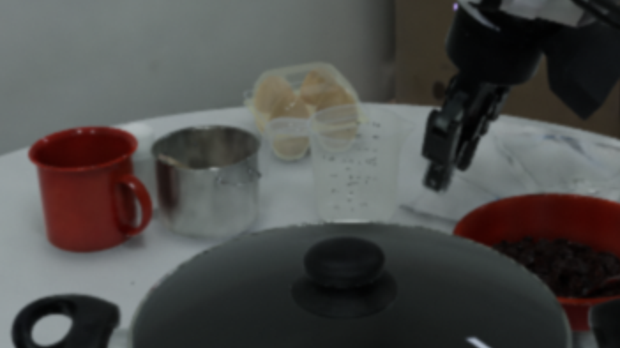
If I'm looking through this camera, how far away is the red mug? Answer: 0.967 m.
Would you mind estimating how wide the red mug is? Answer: 0.086 m.
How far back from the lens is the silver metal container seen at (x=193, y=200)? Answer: 0.980 m.
